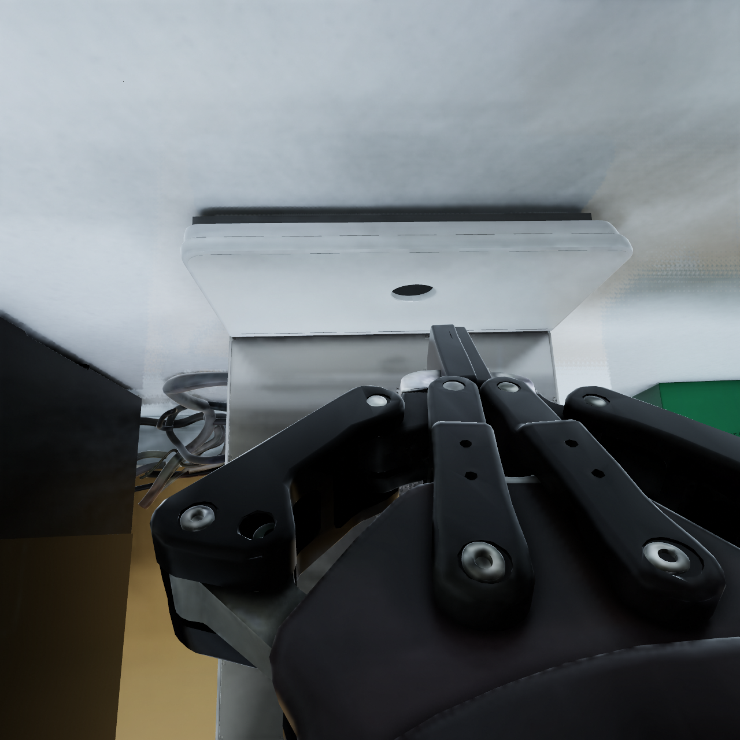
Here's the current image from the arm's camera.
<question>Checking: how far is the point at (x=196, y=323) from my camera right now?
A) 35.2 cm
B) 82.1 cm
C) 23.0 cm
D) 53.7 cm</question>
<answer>A</answer>
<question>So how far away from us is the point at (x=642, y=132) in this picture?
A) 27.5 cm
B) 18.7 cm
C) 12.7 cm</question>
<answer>B</answer>
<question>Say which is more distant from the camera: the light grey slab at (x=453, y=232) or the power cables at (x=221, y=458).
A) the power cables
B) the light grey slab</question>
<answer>A</answer>
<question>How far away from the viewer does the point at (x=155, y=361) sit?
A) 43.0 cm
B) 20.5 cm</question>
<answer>A</answer>
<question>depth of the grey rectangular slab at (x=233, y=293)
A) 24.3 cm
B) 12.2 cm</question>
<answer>A</answer>
